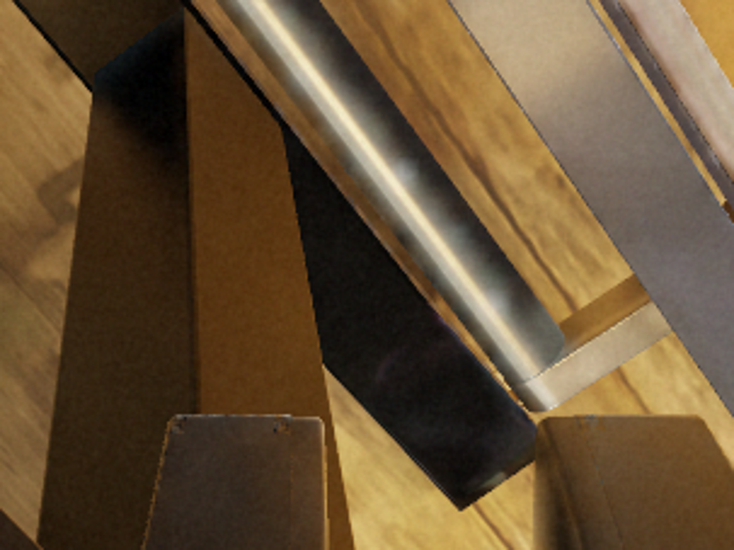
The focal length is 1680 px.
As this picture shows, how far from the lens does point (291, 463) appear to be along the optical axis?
0.212ft

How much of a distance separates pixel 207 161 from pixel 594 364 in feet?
1.130

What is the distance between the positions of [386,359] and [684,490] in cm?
86.0

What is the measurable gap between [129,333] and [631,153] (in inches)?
10.94

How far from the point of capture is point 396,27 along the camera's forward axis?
101.0 centimetres

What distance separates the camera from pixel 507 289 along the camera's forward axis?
1.053 feet

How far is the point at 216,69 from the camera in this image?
0.787m

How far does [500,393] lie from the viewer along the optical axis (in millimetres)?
955

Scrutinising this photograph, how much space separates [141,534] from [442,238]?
0.143 metres

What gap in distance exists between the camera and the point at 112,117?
29.03 inches

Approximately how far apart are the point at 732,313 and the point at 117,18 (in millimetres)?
576

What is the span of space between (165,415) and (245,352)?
0.073 m

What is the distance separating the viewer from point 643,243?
0.931 feet

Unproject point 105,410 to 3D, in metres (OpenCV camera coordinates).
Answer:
(-0.077, 0.040, 0.490)

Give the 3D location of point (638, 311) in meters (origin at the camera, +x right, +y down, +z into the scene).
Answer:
(0.052, 0.007, 0.324)

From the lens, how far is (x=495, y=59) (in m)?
0.268

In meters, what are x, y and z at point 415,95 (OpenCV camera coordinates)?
(0.029, -0.109, 1.029)

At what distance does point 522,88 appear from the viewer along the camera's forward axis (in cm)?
27.1

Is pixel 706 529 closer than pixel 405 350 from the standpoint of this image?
Yes
